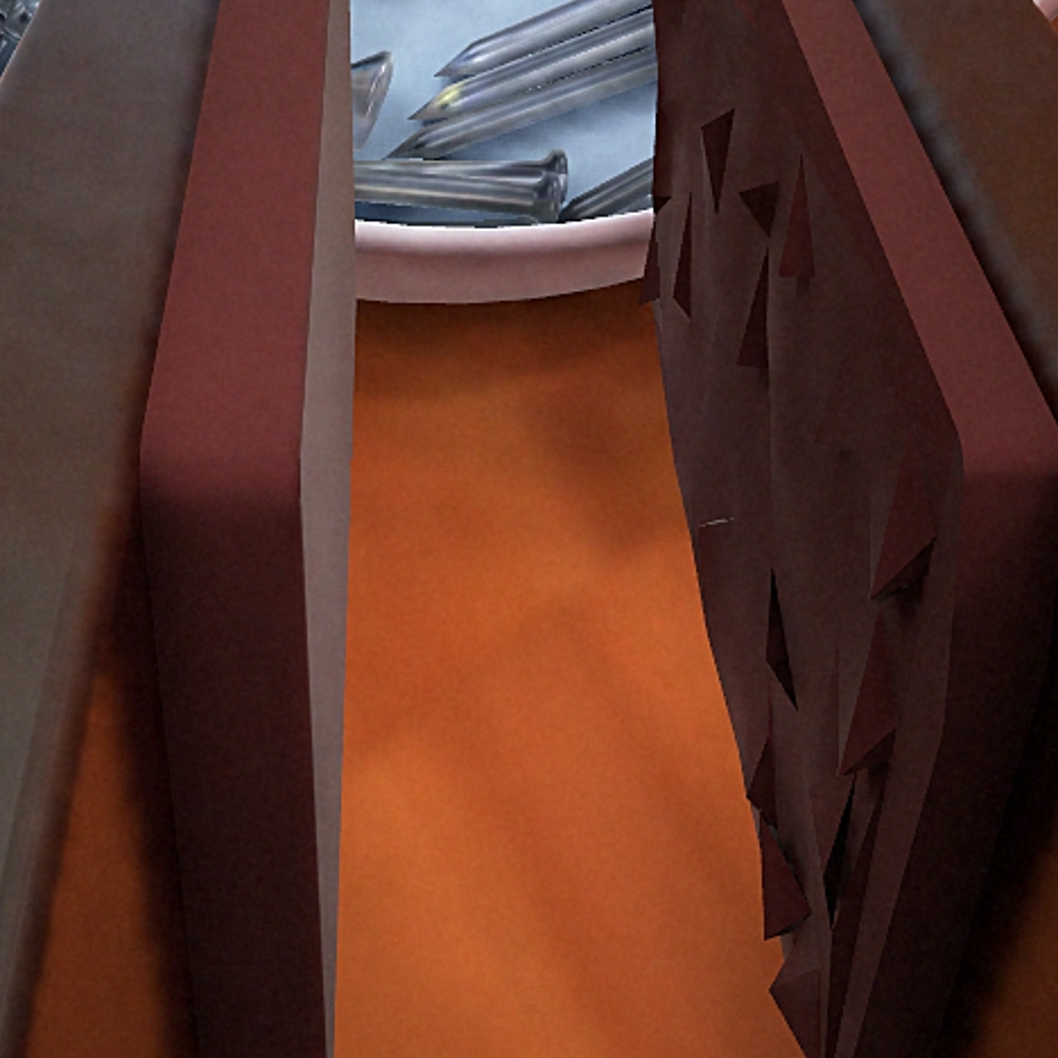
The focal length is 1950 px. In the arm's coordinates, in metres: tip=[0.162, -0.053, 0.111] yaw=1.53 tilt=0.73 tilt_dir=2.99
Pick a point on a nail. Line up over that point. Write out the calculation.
Nail: at (602, 46)
Where the gripper would land: (407, 245)
Offset right in the picture ≈ 0.012 m
Offset up in the picture ≈ 0.014 m
Picture right, in the arm's axes = (cos(yaw), sin(yaw)) = (cos(1.53), sin(1.53)) = (0.041, 0.999)
Picture up, in the arm's axes = (-sin(yaw), cos(yaw)) = (-0.999, 0.041)
Move = offset right × picture right + offset up × picture up = 0.012 × (0.041, 0.999) + 0.014 × (-0.999, 0.041) = (-0.013, 0.013) m
Goal = tip + move = (0.162, -0.053) + (-0.013, 0.013) = (0.149, -0.040) m
Length of the move = √((-0.013)² + 0.013²) = 0.018 m
Lined up before moving (within 0.02 m)? 0.018 < 0.02, so yes
